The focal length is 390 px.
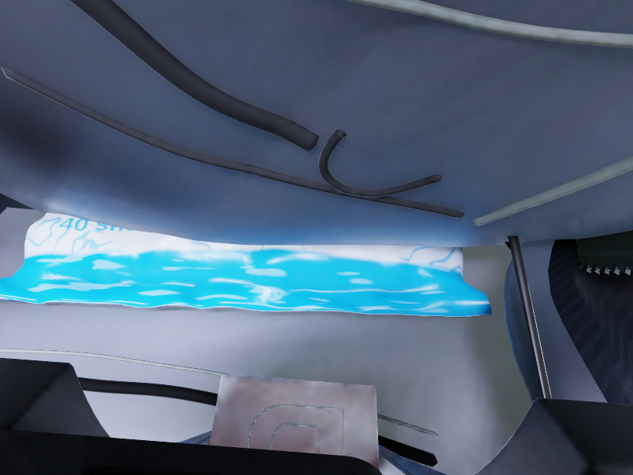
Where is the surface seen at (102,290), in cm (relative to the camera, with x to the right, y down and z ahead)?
(-9.8, 2.5, 17.3)

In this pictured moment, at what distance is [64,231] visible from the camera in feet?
0.573

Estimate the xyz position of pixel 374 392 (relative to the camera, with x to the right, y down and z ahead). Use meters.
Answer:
(0.019, 0.051, 0.130)

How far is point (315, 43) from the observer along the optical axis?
2.89 inches

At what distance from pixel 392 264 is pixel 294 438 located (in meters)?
0.087

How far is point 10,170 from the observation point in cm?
14.5

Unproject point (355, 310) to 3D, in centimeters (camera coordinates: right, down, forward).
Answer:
(1.7, 3.2, 17.4)

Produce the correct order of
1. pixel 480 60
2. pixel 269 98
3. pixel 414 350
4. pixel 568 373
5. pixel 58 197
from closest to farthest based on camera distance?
pixel 480 60 < pixel 269 98 < pixel 568 373 < pixel 58 197 < pixel 414 350

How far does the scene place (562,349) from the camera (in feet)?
0.430

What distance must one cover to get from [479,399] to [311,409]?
0.284 ft

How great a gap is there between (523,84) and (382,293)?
0.402 feet

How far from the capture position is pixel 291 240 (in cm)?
16.6

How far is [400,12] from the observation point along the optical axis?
66mm

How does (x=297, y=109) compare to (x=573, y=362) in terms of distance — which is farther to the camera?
(x=573, y=362)

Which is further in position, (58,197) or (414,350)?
(414,350)

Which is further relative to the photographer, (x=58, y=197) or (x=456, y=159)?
(x=58, y=197)

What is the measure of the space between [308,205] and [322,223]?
0.015 meters

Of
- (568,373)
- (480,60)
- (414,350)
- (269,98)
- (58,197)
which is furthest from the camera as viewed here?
(414,350)

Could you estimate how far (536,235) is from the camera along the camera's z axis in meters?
0.143

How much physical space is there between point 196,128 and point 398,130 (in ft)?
0.172

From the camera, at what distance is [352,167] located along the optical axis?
0.354 ft

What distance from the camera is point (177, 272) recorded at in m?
0.174
